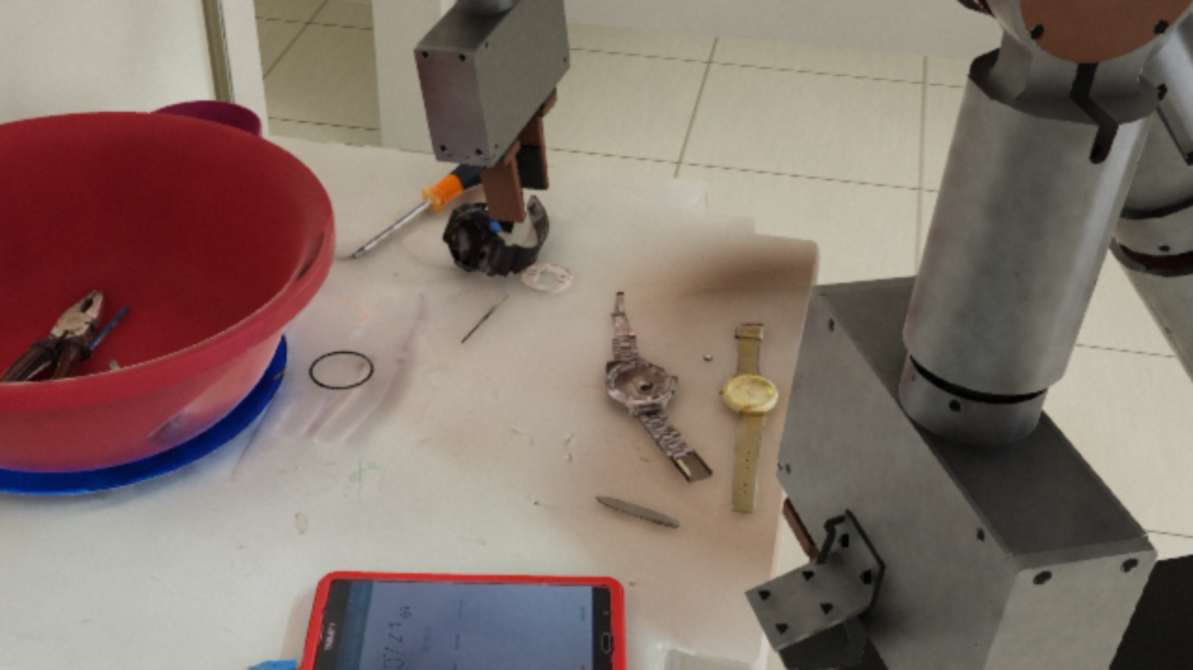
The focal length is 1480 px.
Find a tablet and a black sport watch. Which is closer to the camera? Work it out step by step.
Tablet: at (395, 618), depth ≈ 86.7 cm
Black sport watch: at (468, 248), depth ≈ 116.8 cm
Compare the depths: 86.7 < 116.8
Closer: tablet
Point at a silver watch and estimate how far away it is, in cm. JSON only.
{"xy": [648, 384], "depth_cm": 105.7}
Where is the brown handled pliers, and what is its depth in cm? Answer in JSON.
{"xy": [67, 347], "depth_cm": 105.5}
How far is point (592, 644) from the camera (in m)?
0.852
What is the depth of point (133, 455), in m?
0.959
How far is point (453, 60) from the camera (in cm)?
94.4
